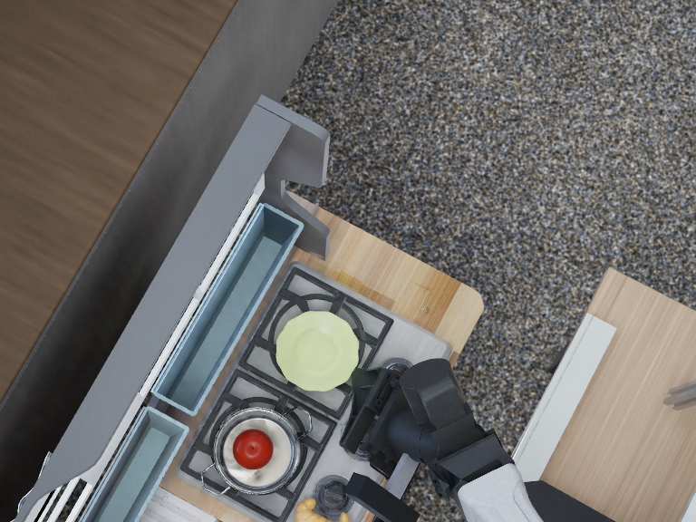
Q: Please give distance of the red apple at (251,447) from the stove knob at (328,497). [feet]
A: About 0.4 ft
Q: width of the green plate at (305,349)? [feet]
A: About 0.3 ft
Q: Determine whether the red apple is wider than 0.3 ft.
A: No
